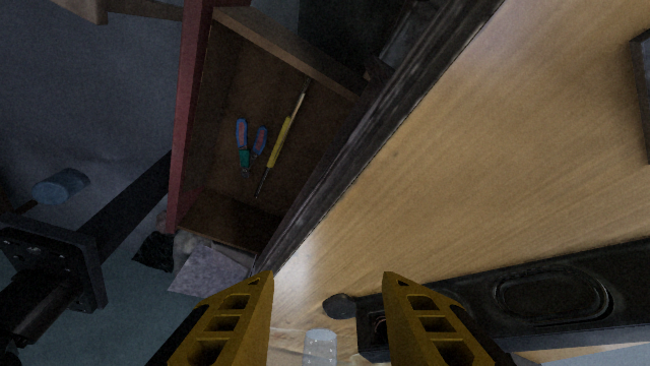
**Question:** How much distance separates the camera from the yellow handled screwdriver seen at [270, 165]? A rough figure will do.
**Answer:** 48 cm

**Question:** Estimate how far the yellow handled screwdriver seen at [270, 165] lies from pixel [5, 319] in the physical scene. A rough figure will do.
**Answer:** 37 cm

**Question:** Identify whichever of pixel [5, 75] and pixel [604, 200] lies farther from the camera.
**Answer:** pixel [5, 75]

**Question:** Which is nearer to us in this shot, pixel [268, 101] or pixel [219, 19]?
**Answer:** pixel [219, 19]

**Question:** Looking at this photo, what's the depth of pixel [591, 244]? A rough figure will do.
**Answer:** 22 cm

